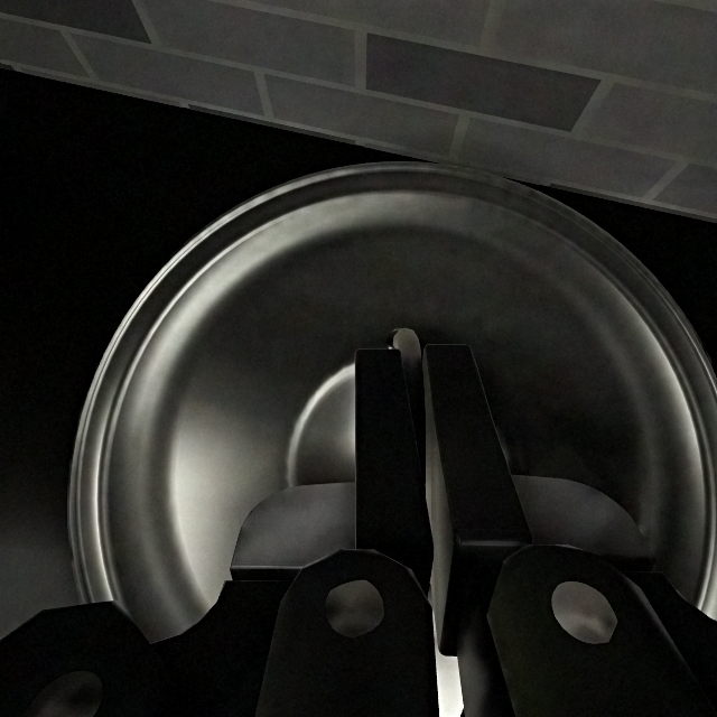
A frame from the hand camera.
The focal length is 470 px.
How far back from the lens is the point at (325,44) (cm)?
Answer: approx. 9.0 centimetres
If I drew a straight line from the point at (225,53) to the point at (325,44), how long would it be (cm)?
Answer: approx. 2.3 centimetres
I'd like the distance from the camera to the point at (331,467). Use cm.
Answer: approx. 9.0 centimetres
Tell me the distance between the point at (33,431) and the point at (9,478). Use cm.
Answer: approx. 1.0 centimetres
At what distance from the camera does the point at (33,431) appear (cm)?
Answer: approx. 9.6 centimetres
